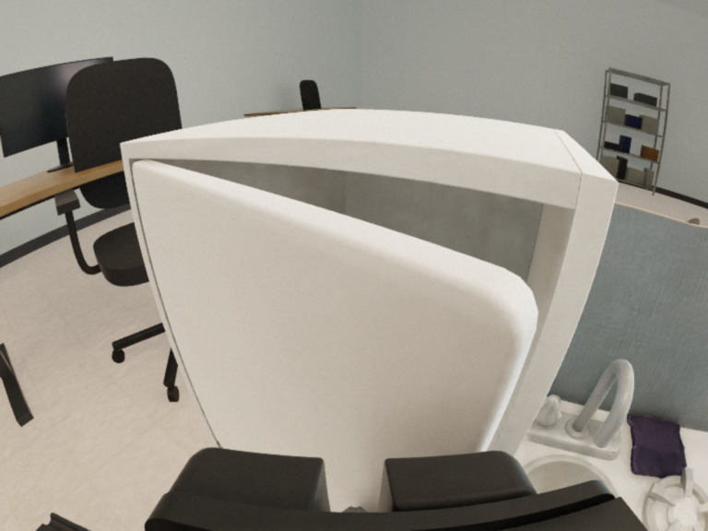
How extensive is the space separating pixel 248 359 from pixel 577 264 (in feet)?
0.454

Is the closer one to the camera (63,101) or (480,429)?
(480,429)

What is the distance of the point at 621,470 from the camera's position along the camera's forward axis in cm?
31.5

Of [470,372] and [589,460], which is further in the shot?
[589,460]

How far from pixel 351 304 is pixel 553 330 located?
78mm

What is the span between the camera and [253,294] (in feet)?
0.398

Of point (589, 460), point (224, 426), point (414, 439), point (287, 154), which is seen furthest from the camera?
point (589, 460)

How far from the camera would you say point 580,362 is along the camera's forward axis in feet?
1.360

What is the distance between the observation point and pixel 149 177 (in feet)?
0.584

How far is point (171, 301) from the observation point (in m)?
0.235

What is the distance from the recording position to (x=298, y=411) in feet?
0.434

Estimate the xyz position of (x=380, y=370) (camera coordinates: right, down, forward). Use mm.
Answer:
(7, 26, 85)

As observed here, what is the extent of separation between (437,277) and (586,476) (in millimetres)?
480

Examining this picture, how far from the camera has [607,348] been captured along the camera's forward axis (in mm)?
386

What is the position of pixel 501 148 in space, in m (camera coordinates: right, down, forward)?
(0.054, -0.043, 0.116)

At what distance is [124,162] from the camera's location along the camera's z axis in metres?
0.214

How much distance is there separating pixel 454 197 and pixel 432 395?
0.373 metres
